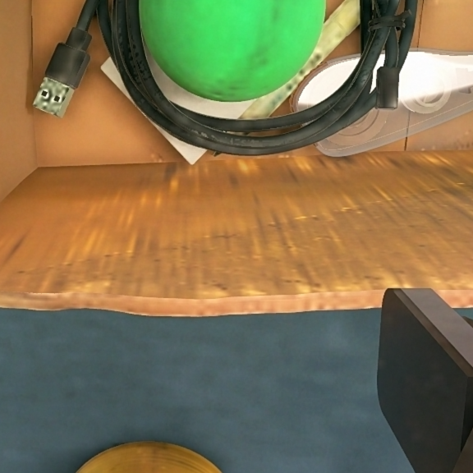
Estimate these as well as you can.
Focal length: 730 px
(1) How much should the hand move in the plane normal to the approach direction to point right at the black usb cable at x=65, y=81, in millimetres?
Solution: Left 45 millimeters / up 37 millimeters.
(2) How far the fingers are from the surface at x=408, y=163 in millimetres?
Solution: 189 millimeters.
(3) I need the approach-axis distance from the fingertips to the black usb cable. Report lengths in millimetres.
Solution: 166 millimeters.
